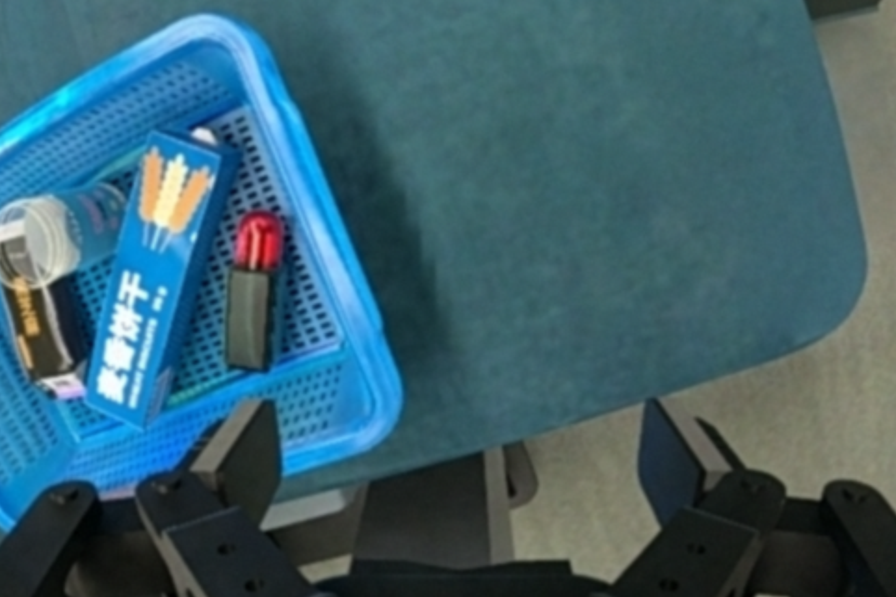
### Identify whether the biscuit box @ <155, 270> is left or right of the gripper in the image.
Left

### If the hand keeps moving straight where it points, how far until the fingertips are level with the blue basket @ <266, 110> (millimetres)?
188 millimetres

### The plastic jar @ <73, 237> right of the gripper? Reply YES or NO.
NO

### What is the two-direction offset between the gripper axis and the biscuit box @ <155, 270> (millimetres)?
Left 196 millimetres and down 14 millimetres

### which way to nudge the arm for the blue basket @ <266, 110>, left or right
Left

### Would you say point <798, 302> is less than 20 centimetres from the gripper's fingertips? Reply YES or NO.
NO

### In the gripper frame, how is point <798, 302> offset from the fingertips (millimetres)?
Right 260 millimetres, down 42 millimetres and forward 294 millimetres

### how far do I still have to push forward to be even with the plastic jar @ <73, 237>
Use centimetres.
20.6 centimetres

